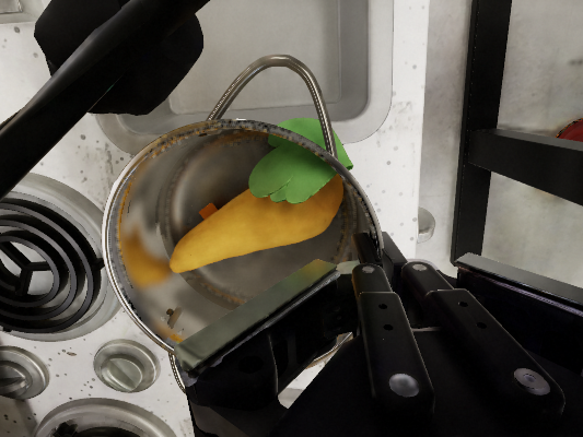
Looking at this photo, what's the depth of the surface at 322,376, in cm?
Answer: ~8 cm
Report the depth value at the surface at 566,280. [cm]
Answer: ~88 cm
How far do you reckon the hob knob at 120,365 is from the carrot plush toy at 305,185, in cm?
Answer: ~23 cm
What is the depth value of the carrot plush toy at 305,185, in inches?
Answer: ~6 in
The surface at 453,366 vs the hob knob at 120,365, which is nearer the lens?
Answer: the surface at 453,366
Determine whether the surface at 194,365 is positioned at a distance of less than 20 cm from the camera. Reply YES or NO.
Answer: YES
